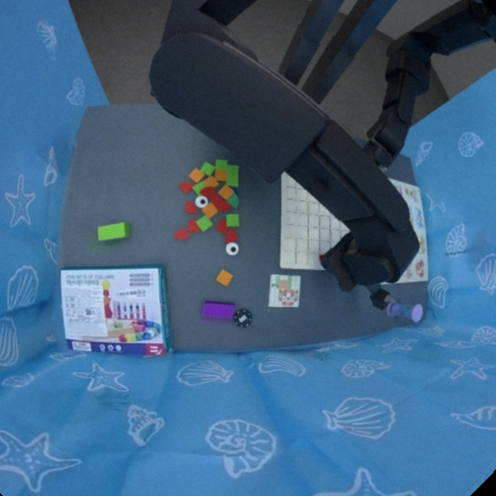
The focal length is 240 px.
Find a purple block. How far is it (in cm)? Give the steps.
Position in the image: (222, 308)
Opposite edges: (203, 308), (233, 310)
Apparent span = sqrt((233 - 203)^2 + (310 - 308)^2) = 30 px
True span ≈ 5.9 cm
Distance from the camera = focal length * true span / apparent span = 240 * 5.9 / 30 = 47.2 cm
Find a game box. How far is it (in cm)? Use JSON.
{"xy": [92, 304], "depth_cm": 39.4}
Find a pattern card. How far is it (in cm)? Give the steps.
Position in the image: (278, 297)
Opposite edges: (283, 306), (285, 275)
Apparent span = sqrt((285 - 283)^2 + (306 - 275)^2) = 31 px
True span ≈ 6.6 cm
Distance from the camera = focal length * true span / apparent span = 240 * 6.6 / 31 = 51.1 cm
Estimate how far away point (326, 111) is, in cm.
146.7
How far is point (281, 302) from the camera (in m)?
0.479
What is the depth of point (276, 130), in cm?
18.2
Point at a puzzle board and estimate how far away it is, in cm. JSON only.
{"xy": [416, 278], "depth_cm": 54.6}
